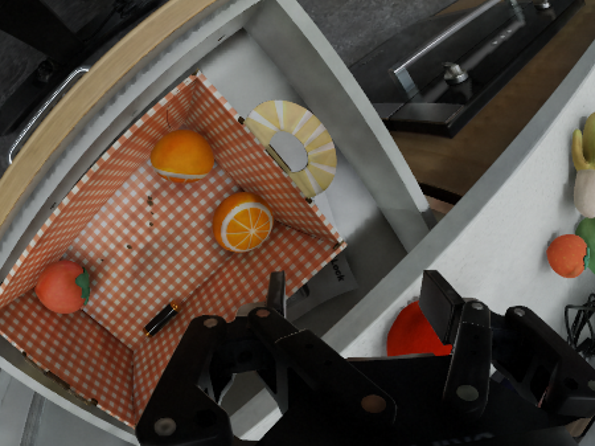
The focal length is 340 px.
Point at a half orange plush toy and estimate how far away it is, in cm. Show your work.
Position in the image: (246, 217)
Endpoints: (219, 244), (264, 199)
Span in pixels = √((264 − 219)² + (244 − 199)²) = 64 px
Real span ≈ 5.7 cm
Distance from the camera = focal length × real span ÷ span in pixels = 340 × 5.7 ÷ 64 = 30.3 cm
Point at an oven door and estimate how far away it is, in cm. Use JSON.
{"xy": [386, 86], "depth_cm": 56.0}
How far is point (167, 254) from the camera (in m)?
0.32
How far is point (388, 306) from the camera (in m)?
0.25
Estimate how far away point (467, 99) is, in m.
0.36
